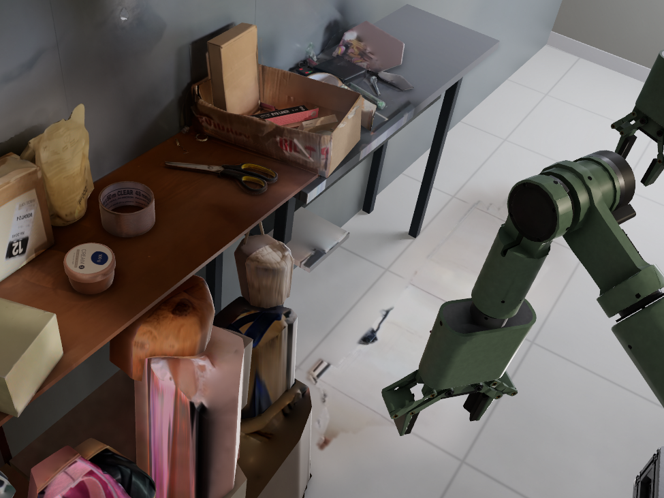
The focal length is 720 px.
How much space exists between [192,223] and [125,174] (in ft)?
0.579

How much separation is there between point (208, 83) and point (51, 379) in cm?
67.9

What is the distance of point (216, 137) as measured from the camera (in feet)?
4.653

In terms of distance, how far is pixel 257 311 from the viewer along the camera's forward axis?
4.553ft

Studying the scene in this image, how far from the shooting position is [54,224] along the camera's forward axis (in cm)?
117.9

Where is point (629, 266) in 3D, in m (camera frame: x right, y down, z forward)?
(0.240, 0.014, 0.581)

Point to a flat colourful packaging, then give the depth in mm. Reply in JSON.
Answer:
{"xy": [372, 43], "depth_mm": 1756}

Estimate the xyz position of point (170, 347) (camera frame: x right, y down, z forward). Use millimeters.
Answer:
(-245, 149, 1100)

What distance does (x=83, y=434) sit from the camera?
4.194 feet

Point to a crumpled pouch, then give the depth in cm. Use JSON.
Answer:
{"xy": [57, 148], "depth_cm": 110.6}

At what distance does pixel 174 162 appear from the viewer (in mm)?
1333

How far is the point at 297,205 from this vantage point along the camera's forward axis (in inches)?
64.78

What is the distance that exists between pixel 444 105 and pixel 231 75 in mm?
890

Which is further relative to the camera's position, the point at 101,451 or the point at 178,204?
the point at 178,204

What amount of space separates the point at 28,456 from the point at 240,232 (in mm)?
524

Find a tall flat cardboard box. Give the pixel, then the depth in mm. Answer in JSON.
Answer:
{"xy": [234, 65], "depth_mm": 1365}

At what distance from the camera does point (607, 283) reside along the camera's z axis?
23.81 inches

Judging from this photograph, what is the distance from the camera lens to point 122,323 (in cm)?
105.1

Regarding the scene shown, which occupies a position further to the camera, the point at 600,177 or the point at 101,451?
the point at 101,451
